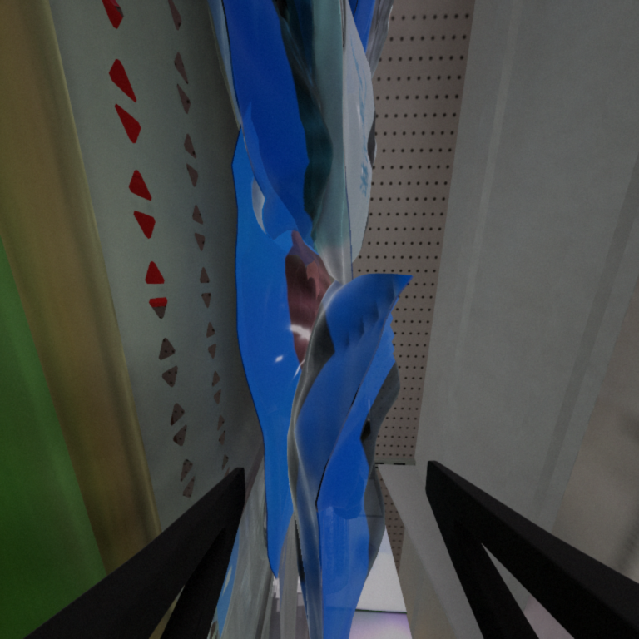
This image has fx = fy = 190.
Q1. What's the depth of the surface at x=304, y=373 in this frame? Round it. Tell me briefly.
A1. 4 inches, roughly.

Q2. What's the depth of the surface at x=341, y=185 in this frame? Round it. Tell me briefly.
A2. 4 inches, roughly.

Q3. What's the depth of the surface at x=334, y=101 in this frame? Round it. Tell me briefly.
A3. 4 inches, roughly.

Q4. What's the depth of the surface at x=349, y=265 in this frame? Round it. Tell me briefly.
A4. 3 inches, roughly.

Q5. Check whether the distance from the camera to the blue plastic packet at x=334, y=383 is below 1 inch. (yes/no)
A5. No.

Q6. Give an estimate of the distance between the blue plastic packet at x=334, y=383 and the surface at x=434, y=471. Round it. Tell me briefly.
A6. Straight line: 2 inches.

Q7. How far is the surface at x=342, y=172 from where the picture was taken? Round it. Tell me briefly.
A7. Roughly 4 inches from the viewpoint.

